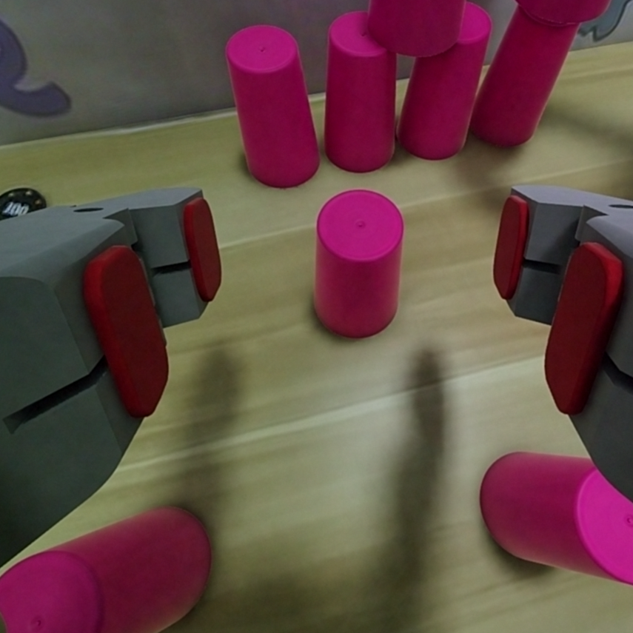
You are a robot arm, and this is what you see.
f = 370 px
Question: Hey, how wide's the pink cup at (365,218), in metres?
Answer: 0.046 m.

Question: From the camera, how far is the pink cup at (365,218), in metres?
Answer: 0.185 m.

